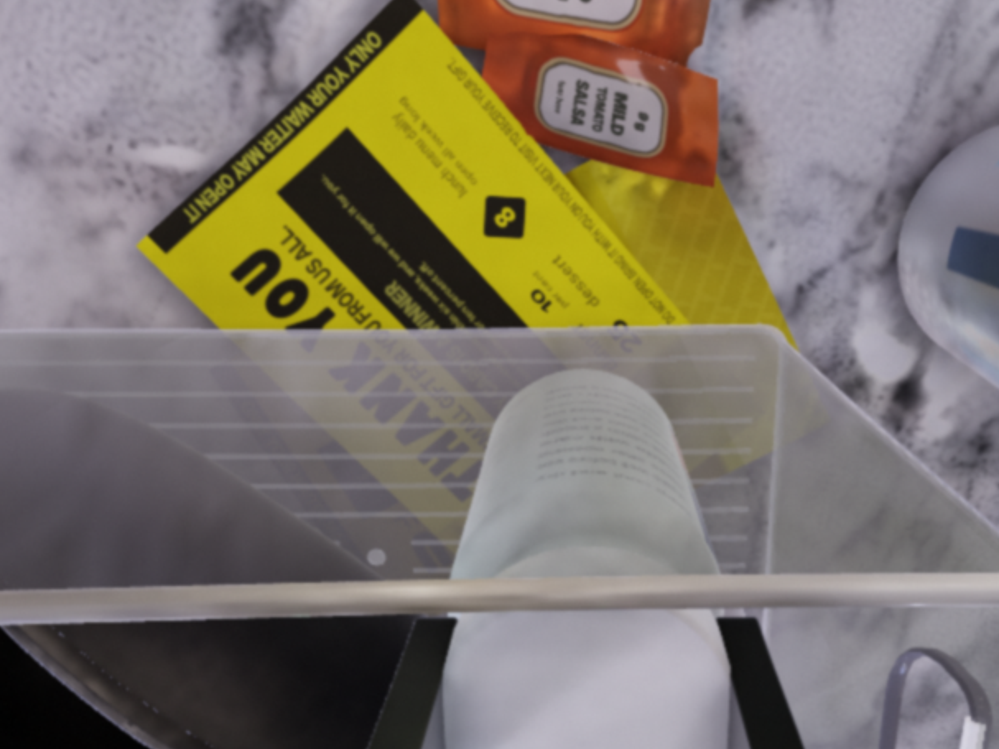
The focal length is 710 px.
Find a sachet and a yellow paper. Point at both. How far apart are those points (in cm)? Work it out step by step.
Sachet: at (606, 104), depth: about 18.5 cm
Yellow paper: at (710, 247), depth: about 20.0 cm
Gap in the image plane: about 4.6 cm
Depth gap = 20.0 - 18.5 = 1.5 cm
Straight-line distance = sqrt(gap in the image plane^2 + depth gap^2) = sqrt(4.6^2 + 1.5^2) = 4.8 cm
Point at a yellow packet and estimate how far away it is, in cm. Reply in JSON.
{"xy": [389, 191], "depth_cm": 19.4}
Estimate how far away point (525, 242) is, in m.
0.198
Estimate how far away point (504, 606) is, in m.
0.083
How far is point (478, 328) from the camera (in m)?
0.204
